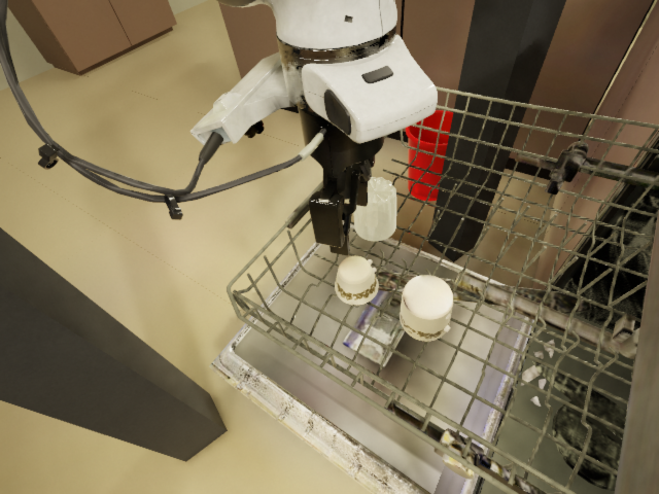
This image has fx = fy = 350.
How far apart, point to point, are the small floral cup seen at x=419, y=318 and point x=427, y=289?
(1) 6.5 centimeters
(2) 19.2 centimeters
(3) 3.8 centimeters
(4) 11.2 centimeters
3
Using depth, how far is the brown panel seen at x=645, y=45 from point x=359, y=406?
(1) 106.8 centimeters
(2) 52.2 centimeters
1
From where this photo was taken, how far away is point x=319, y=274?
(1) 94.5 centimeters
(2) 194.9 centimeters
1
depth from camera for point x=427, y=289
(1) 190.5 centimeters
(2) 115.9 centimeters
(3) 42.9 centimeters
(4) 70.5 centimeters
3
